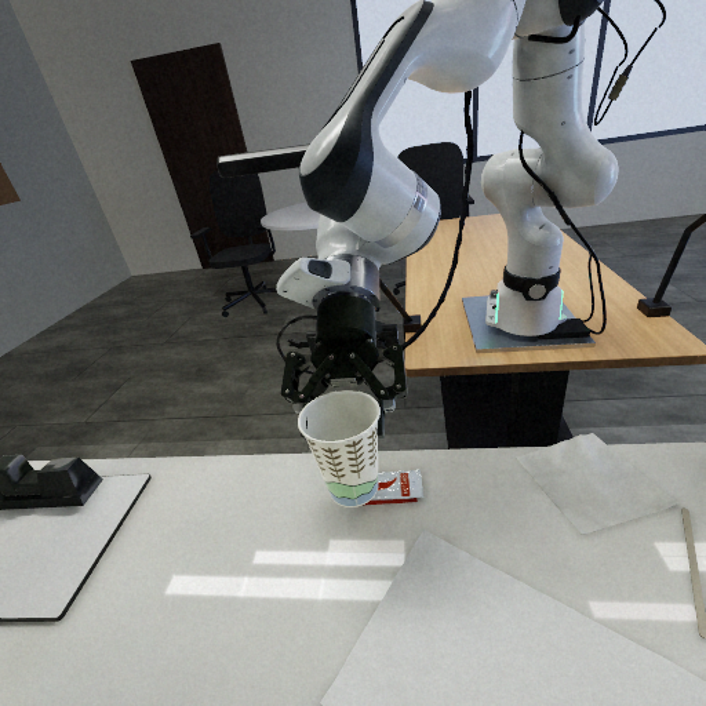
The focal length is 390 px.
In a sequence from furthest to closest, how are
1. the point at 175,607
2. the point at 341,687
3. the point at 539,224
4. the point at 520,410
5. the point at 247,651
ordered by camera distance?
the point at 520,410, the point at 539,224, the point at 175,607, the point at 247,651, the point at 341,687

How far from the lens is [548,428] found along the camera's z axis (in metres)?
1.045

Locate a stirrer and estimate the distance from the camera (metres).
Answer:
[687,517], 0.421 metres

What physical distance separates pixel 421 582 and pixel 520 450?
0.760 ft

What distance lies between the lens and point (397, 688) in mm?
331

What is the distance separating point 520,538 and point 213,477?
1.357ft

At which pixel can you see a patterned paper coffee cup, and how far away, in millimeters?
(356, 479), 424 millimeters

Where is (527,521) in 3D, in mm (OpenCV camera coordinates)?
(198, 192, 445)

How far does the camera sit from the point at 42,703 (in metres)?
0.359

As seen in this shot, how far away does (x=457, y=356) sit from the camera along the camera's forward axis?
93.8cm

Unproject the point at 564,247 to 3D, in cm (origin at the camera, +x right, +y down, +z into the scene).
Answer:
(79.2, -39.5, 146.6)

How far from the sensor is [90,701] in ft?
1.167

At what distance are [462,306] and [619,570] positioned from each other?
85.1 cm

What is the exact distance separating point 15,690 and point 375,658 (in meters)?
0.344

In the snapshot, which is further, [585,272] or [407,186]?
[585,272]

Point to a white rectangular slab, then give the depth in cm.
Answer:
(31, 581), 46.1 cm

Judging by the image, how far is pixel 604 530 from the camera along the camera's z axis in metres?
0.424

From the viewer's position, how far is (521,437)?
3.519 feet

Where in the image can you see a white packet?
(396, 487)

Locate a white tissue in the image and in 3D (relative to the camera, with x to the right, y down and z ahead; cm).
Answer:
(614, 483), at (31.4, 15.7, 47.1)

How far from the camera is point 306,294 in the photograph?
487 mm

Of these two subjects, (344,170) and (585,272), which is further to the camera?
(585,272)
